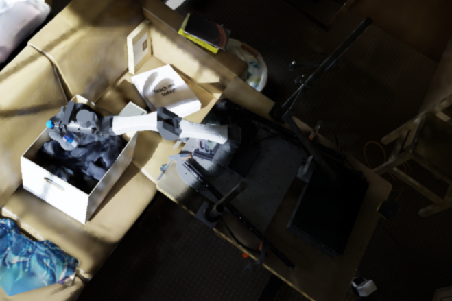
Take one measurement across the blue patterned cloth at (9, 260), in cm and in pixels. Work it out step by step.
Physical span ~ 24.7 cm
Edge pixels: (2, 288), (18, 228)
Apparent span = sqrt((18 - 2)**2 + (288 - 228)**2) = 62 px
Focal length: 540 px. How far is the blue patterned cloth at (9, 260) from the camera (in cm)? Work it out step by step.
Depth = focal length * physical span / apparent span = 540 * 24.7 / 62 = 215.1 cm
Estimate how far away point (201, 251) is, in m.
2.831
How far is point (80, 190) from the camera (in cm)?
214.5
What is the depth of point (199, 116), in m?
2.671
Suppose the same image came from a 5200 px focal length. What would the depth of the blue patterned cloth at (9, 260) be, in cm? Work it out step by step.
Depth = focal length * physical span / apparent span = 5200 * 24.7 / 62 = 2071.6 cm
